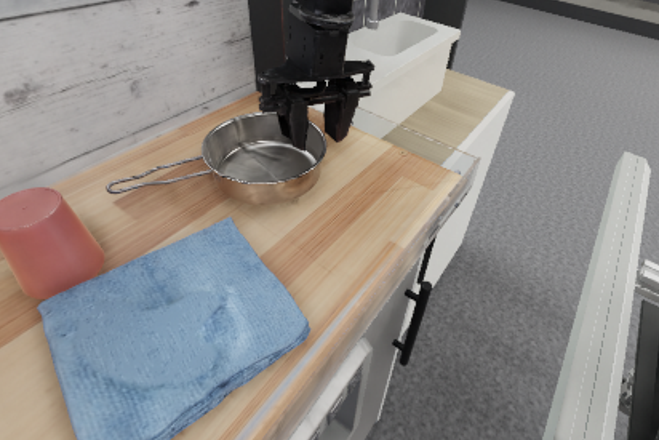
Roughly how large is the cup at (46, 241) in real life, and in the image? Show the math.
Real size: about 6.1 cm
Edge pixels: (19, 191), (71, 287)
Size in pixels = sqrt((71 - 19)^2 + (287 - 191)^2) = 109 px
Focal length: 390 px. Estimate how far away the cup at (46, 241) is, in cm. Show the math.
Distance from the camera = focal length * real size / size in pixels = 390 * 6.1 / 109 = 21.8 cm
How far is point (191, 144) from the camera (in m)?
0.347
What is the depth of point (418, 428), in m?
0.717
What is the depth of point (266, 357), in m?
0.202
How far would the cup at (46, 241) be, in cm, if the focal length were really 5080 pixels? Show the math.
Distance from the camera = focal length * real size / size in pixels = 5080 * 6.1 / 109 = 284.3 cm
